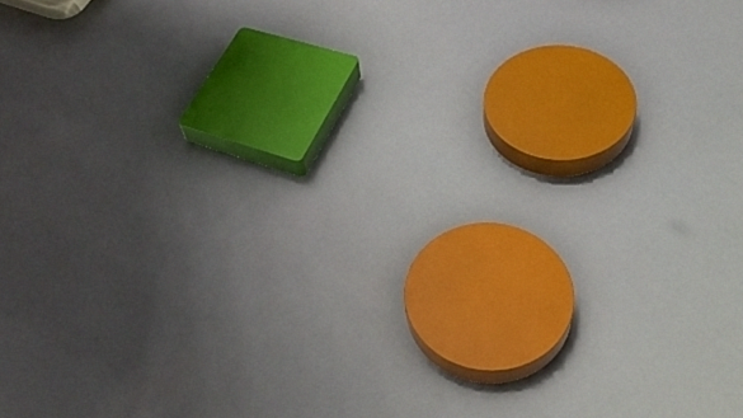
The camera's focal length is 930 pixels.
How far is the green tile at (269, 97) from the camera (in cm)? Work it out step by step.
Actual span ≈ 2.6 cm
Endpoints: (207, 78), (337, 119)
Span in pixels = √((337 - 207)² + (119 - 78)²) = 136 px
Depth = focal length · actual span / span in pixels = 930 · 2.6 / 136 = 17.8 cm
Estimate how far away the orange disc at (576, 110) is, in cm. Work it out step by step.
Actual span ≈ 2.5 cm
Endpoints: (482, 110), (636, 110)
Span in pixels = 636 - 482 = 154 px
Depth = focal length · actual span / span in pixels = 930 · 2.5 / 154 = 15.1 cm
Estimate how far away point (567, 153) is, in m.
0.154
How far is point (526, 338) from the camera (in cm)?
13.7
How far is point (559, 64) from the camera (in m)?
0.164
